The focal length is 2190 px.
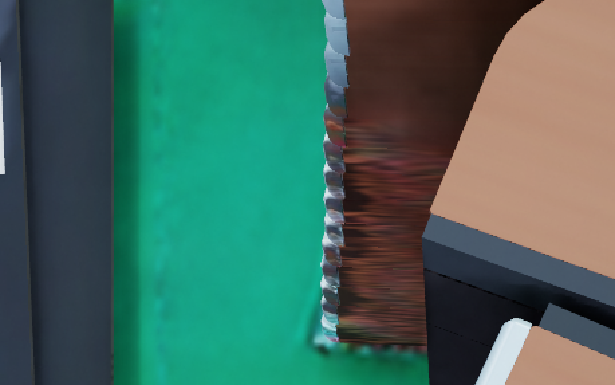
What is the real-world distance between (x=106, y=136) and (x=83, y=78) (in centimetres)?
1.9

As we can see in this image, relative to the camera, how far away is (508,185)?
1.152 feet

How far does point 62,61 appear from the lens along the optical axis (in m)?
0.602

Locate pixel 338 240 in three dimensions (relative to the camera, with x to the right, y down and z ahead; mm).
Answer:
(7, 11, 508)

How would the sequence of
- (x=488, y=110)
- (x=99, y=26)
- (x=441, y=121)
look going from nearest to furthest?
(x=488, y=110), (x=441, y=121), (x=99, y=26)

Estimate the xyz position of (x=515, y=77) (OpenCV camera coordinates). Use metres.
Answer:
(0.034, -0.019, 0.358)

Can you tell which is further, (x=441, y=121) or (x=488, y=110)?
(x=441, y=121)

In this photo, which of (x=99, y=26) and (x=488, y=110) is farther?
(x=99, y=26)

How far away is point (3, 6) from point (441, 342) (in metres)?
0.245

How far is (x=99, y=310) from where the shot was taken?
0.575m

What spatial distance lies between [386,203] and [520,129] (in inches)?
5.12

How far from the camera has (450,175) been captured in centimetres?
35.3

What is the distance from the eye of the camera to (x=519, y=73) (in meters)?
0.358

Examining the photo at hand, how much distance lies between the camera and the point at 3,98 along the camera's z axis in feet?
1.949

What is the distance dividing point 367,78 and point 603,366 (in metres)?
0.101

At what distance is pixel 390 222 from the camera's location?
0.494 metres

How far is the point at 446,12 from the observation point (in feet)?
1.288

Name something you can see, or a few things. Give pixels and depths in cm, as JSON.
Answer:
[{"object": "dark grey flat panel", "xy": [59, 86], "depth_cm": 59.9}]
